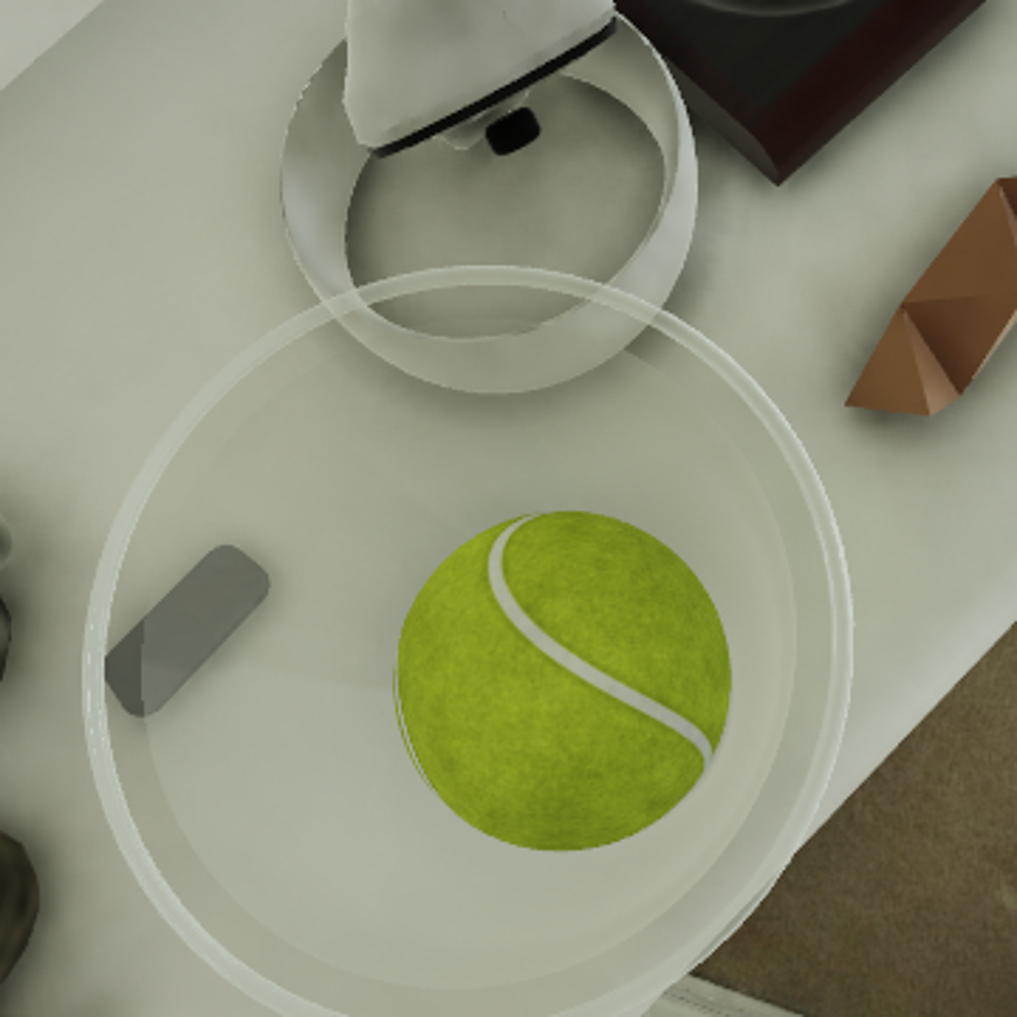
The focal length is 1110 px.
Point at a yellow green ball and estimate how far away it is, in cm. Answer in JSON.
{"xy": [605, 634], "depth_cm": 17.7}
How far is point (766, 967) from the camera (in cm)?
134.3
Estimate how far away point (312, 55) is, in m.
0.284
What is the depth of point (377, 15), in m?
0.211
